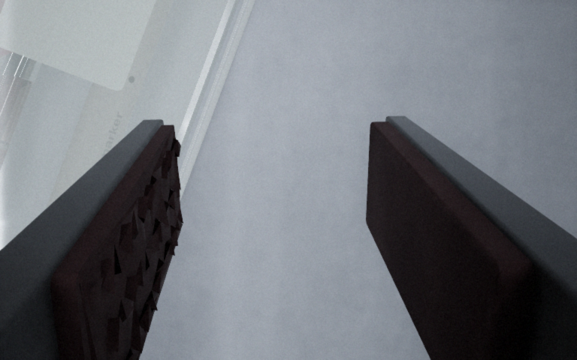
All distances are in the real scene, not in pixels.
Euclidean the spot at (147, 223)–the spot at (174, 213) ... 2.0 cm
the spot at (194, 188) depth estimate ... 15.7 cm
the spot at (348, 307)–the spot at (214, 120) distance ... 6.7 cm
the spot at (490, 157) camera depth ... 16.4 cm
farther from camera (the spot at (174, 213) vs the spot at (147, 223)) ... the spot at (174, 213)
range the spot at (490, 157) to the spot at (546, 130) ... 1.9 cm
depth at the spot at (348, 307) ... 16.2 cm
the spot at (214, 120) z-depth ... 15.7 cm
